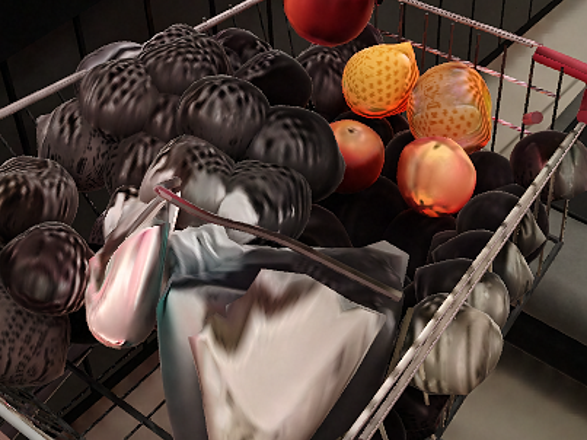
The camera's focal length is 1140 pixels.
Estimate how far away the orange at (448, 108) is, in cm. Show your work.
True size ≈ 8.5 cm
Opposite edges: (406, 108), (491, 108)
Size in pixels = 491 − 406 = 85 px
Depth = focal length × true size ÷ size in pixels = 1140 × 8.5 ÷ 85 = 114.0 cm
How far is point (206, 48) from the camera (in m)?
1.033
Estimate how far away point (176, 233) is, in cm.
90.9
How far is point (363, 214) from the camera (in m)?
1.124
